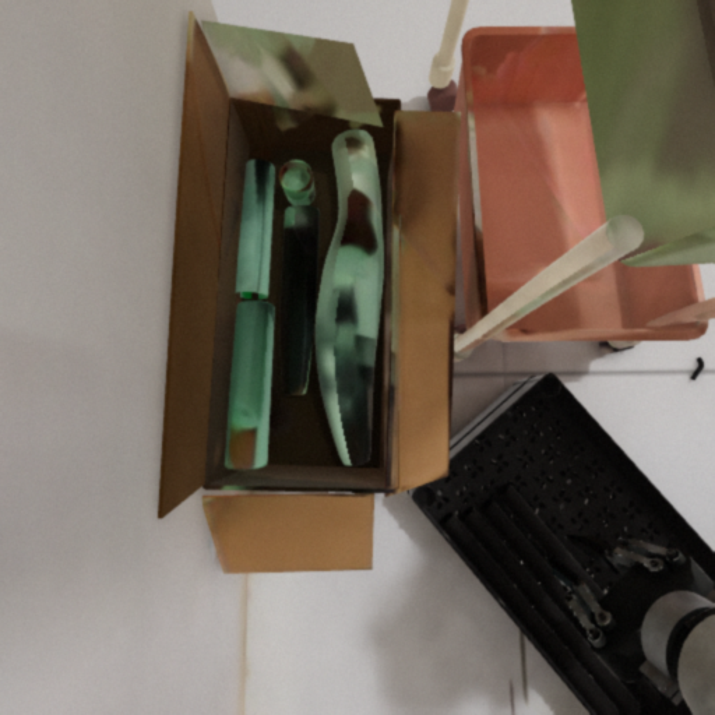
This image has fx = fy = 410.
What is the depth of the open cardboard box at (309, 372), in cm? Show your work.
True span ~ 45.1 cm
Endpoints: (298, 572), (329, 40)
Span in the image = sqrt((329 - 298)**2 + (572 - 40)**2) = 533 px
Depth = focal length * true span / span in the image = 410 * 45.1 / 533 = 34.7 cm
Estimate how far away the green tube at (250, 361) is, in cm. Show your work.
True span ~ 15.2 cm
Endpoints: (245, 469), (254, 300)
Span in the image = sqrt((254 - 245)**2 + (469 - 300)**2) = 169 px
Depth = focal length * true span / span in the image = 410 * 15.2 / 169 = 36.9 cm
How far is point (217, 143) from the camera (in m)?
0.342
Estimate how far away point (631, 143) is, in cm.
19.2
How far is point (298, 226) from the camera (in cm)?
40.6
